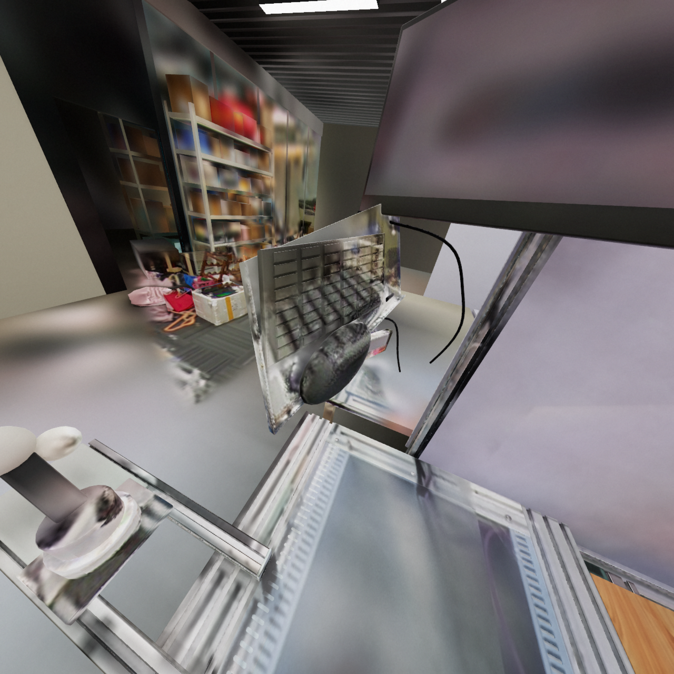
Between the spot at (x=339, y=278) and the spot at (x=166, y=624), the more distant from the lens is the spot at (x=166, y=624).
In the depth comparison of the spot at (x=185, y=547) and the spot at (x=293, y=328), the closer one is the spot at (x=293, y=328).
Relative to the camera, the keyboard located at (x=314, y=295) sits at a depth of 22.9 centimeters.
Measured in 3D, the distance from the spot at (x=602, y=487) to the keyboard located at (x=314, y=295) is 60.5 centimeters.
